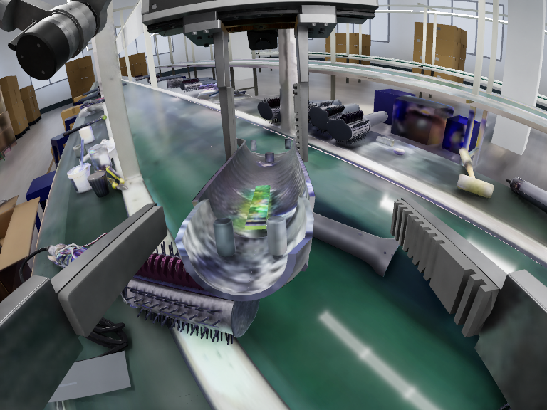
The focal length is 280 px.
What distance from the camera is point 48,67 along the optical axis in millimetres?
199

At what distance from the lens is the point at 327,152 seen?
67.5cm

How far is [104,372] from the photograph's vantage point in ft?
0.688

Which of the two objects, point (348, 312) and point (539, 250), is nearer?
point (348, 312)

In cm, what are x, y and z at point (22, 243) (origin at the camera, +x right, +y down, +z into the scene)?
(-85.9, 13.3, 68.0)

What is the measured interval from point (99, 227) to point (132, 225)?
0.453 meters

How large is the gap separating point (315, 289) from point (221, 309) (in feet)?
0.467

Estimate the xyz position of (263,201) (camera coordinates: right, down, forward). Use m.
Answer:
(-0.004, -0.002, 0.123)

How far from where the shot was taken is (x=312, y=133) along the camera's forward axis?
2.630ft

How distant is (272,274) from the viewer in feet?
0.248

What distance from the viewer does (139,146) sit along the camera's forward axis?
2.692ft

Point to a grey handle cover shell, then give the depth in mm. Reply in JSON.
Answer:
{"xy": [247, 248], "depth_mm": 95}

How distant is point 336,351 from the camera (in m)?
0.251

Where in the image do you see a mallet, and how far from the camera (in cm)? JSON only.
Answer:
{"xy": [469, 184], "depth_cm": 47.3}

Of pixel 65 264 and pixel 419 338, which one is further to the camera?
pixel 65 264

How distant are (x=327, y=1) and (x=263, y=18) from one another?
47 mm

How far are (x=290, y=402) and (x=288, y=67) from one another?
719 mm

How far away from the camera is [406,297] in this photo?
11.73 inches

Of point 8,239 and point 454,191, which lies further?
point 8,239
